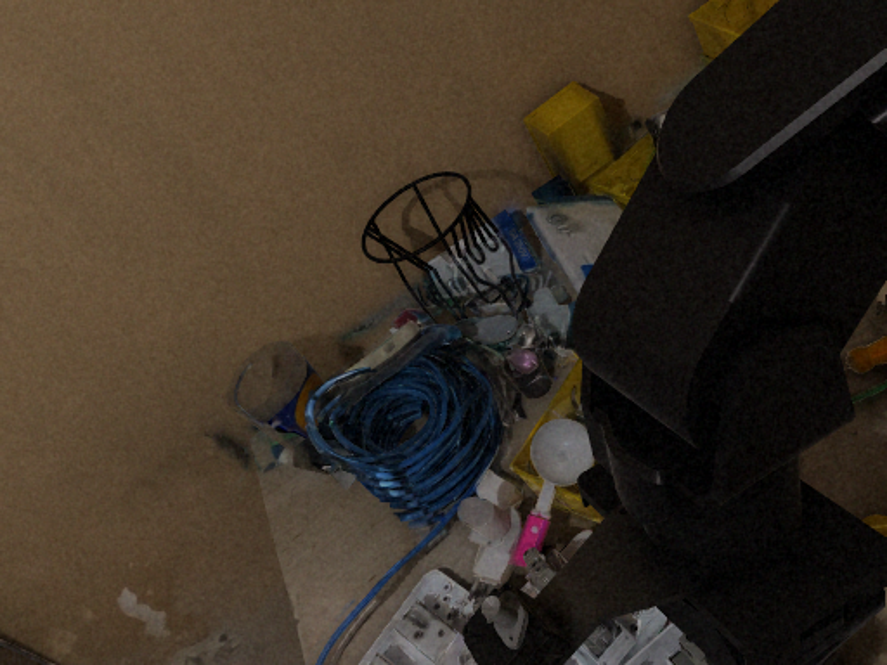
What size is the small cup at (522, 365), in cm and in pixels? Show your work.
Actual span ≈ 4.4 cm
Edge pixels: (508, 351), (548, 391)
Apparent span = √((548 - 508)² + (391 - 351)²) = 57 px
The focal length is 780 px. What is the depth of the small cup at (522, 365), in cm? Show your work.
Distance = focal length × actual span / apparent span = 780 × 4.4 / 57 = 60.2 cm
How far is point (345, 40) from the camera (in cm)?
63.3
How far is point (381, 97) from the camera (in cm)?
66.7
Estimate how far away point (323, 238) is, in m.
0.71
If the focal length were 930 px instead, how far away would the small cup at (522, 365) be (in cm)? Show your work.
Distance = focal length × actual span / apparent span = 930 × 4.4 / 57 = 71.8 cm
